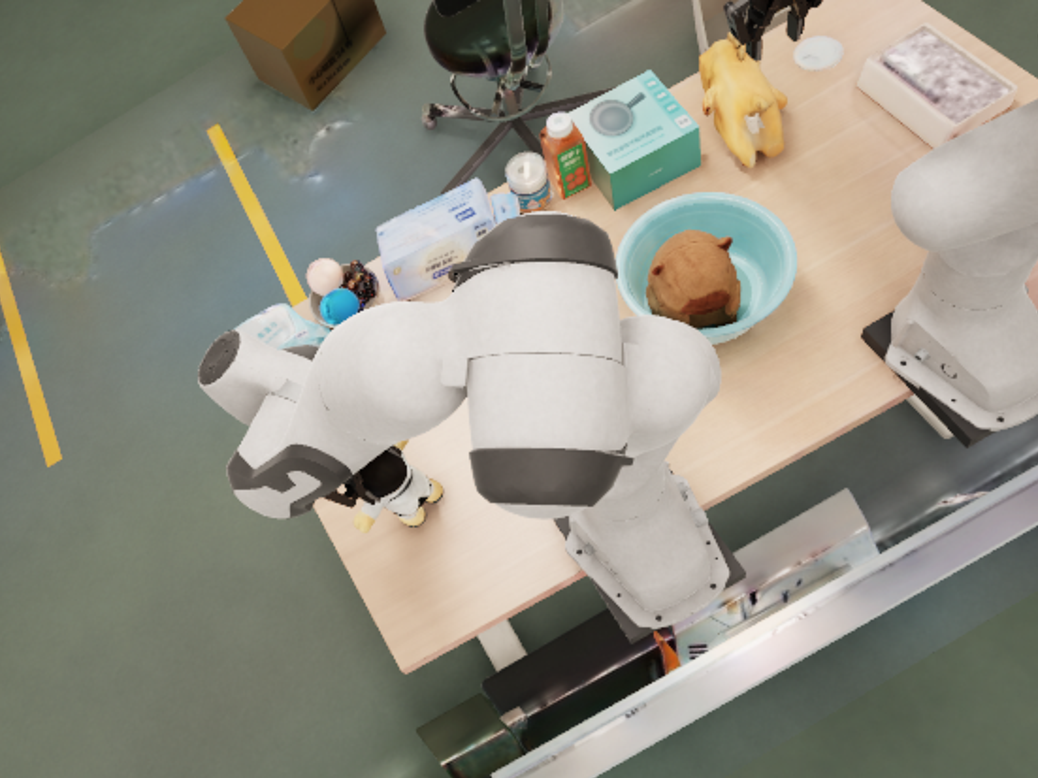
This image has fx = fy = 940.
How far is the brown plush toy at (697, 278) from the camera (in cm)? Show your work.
Physical size ≈ 11.7 cm
Edges: (648, 278), (738, 278)
Apparent size = 738 − 648 = 90 px
Depth = focal length × physical size / apparent size = 940 × 11.7 / 90 = 122.2 cm
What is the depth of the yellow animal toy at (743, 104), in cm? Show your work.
Physical size ≈ 20.6 cm
Edges: (703, 52), (780, 152)
Apparent size = √((780 − 703)² + (152 − 52)²) = 126 px
Depth = focal length × physical size / apparent size = 940 × 20.6 / 126 = 153.7 cm
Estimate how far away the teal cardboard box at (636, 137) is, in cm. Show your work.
Physical size ≈ 17.3 cm
Edges: (612, 90), (662, 186)
Apparent size = √((662 − 612)² + (186 − 90)²) = 108 px
Depth = focal length × physical size / apparent size = 940 × 17.3 / 108 = 150.6 cm
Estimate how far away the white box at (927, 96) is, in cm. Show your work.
Physical size ≈ 14.1 cm
Edges: (904, 126), (965, 49)
Apparent size = √((965 − 904)² + (126 − 49)²) = 98 px
Depth = focal length × physical size / apparent size = 940 × 14.1 / 98 = 135.2 cm
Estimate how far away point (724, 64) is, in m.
1.473
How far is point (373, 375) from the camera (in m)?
0.668
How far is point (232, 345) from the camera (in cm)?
100.4
